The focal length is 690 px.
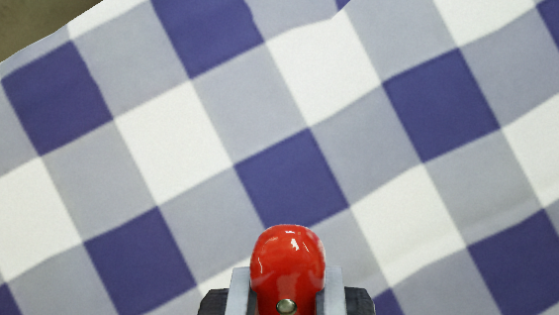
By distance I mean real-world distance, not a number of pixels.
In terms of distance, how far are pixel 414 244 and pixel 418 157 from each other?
41 millimetres

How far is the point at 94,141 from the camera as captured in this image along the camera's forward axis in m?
0.334

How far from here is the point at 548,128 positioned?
0.323 metres

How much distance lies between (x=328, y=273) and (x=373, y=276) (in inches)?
6.58

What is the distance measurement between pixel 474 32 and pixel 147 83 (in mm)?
158

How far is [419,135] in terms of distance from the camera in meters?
0.326

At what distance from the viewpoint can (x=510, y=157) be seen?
32.4cm

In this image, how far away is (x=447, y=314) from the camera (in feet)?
1.068

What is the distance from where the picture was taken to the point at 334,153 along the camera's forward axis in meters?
0.328

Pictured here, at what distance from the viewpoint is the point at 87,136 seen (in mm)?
335

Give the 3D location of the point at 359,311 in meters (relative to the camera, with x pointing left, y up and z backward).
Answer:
(-0.018, -0.035, -0.158)

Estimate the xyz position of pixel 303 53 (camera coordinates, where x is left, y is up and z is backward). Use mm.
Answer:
(-11, 49, -329)

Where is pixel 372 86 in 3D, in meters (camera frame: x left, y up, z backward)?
(-0.044, 0.034, -0.327)

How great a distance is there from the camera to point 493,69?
0.324 m

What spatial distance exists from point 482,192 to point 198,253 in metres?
0.138

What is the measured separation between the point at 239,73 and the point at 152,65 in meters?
0.042

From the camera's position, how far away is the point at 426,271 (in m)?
0.326
